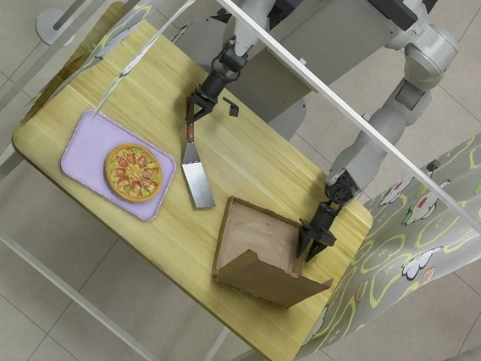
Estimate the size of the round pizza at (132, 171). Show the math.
True size ≈ 16.9 cm
Edge pixels: (111, 151), (155, 194)
Size in pixels = √((155 - 111)² + (194 - 151)²) = 62 px
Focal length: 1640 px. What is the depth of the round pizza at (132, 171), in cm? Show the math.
Depth = focal length · true size / size in pixels = 1640 · 16.9 / 62 = 447.0 cm
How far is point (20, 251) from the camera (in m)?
4.922
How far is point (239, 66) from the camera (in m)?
4.513
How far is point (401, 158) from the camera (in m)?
3.429
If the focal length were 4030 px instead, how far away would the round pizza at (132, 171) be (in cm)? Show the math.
Depth = focal length · true size / size in pixels = 4030 · 16.9 / 62 = 1098.5 cm
